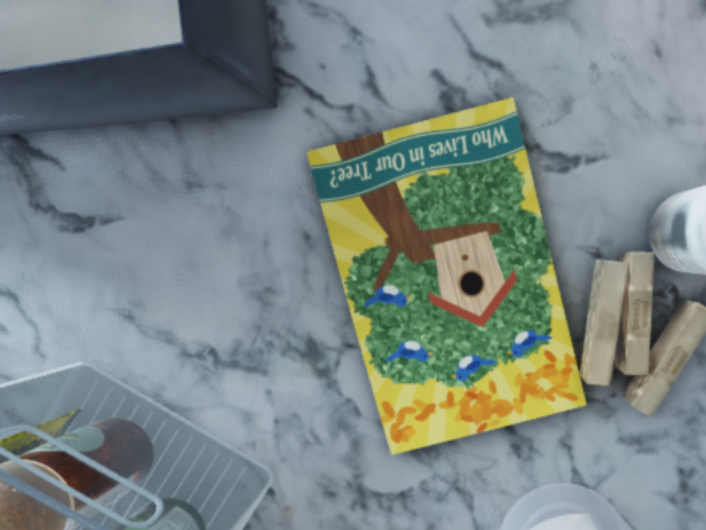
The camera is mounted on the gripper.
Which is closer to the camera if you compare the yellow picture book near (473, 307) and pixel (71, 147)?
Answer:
yellow picture book near (473, 307)
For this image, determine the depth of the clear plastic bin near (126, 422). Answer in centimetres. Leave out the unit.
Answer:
36.8
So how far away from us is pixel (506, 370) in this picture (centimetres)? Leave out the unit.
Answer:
35.3
